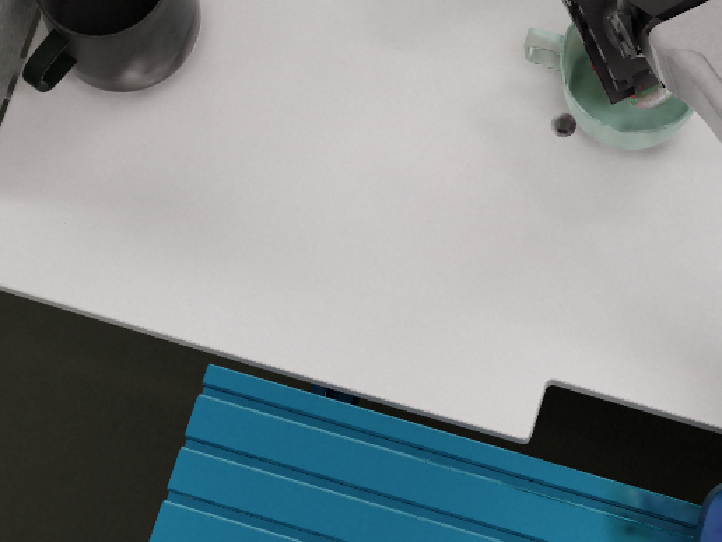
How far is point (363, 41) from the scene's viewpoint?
7.072 ft

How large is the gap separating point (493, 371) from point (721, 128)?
1.471 ft

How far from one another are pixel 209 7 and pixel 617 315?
0.44 metres

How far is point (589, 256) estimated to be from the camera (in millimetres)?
2090

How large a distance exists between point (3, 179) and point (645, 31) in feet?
2.14

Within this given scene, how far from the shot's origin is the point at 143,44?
2.07 metres

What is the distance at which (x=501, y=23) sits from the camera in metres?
2.15

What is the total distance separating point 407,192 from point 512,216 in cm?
9.0

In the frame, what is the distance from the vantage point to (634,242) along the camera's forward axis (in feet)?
6.85

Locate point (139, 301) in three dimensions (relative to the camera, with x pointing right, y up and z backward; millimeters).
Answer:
(-183, -25, -2116)

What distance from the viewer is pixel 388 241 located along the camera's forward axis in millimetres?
2109

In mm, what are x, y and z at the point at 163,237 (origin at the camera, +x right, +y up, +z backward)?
(-164, 28, -2128)

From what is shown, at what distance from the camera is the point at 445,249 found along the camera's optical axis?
2103 millimetres

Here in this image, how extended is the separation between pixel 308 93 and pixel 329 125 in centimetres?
3.4

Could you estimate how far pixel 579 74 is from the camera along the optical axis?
2.13 m

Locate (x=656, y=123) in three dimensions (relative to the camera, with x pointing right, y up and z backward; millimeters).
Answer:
(246, 122, -2110)

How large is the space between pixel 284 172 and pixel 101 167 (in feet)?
0.51

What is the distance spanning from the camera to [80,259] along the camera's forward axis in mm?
2130
